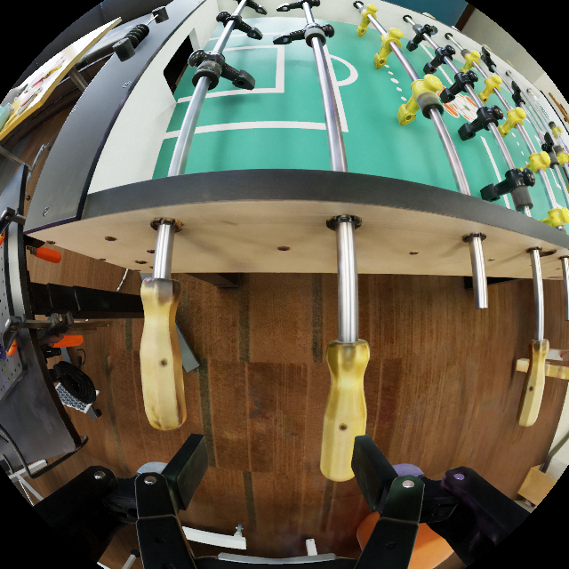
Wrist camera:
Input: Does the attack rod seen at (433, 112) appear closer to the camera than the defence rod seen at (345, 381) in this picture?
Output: Nope.
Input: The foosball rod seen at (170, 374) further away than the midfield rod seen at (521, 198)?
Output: Nope.
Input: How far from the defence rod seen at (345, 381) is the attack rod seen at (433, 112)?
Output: Approximately 33.1 cm.
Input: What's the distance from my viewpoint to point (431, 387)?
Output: Approximately 94.3 cm.
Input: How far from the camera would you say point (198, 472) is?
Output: Approximately 7.6 cm.
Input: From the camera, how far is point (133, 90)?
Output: Approximately 16.6 cm.
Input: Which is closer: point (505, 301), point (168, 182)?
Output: Point (168, 182).
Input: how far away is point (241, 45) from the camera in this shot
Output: Approximately 30.5 cm.
